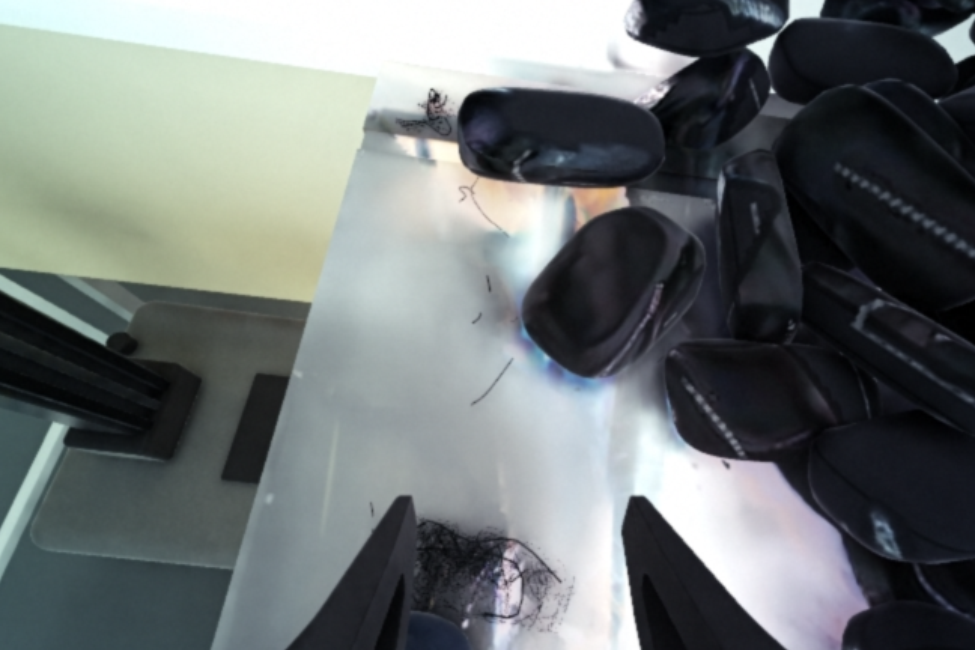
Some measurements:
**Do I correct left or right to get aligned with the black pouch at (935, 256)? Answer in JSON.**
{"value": "right"}

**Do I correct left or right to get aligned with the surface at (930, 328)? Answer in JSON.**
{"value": "right"}

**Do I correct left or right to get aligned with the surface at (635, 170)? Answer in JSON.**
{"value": "right"}

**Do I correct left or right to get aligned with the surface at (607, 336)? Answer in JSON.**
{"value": "right"}

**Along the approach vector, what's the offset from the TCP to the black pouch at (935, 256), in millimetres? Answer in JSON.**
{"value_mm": 152}

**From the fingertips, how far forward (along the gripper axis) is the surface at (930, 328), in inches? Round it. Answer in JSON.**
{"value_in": 5}

